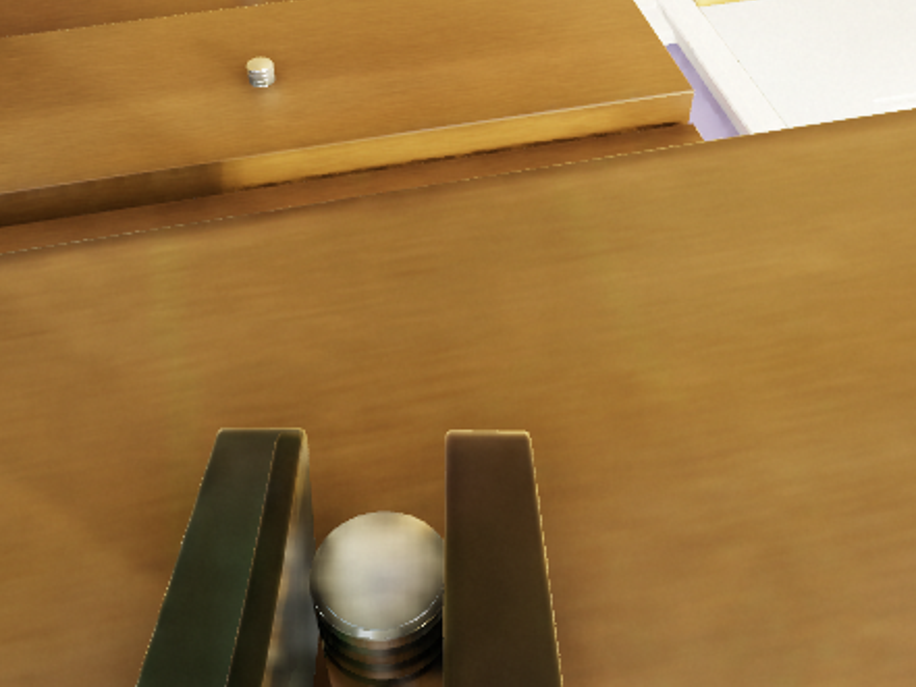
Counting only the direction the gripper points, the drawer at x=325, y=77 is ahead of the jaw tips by 38.0 cm.
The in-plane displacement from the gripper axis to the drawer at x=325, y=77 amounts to 5.0 cm left and 6.6 cm down.
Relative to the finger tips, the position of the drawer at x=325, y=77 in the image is higher.
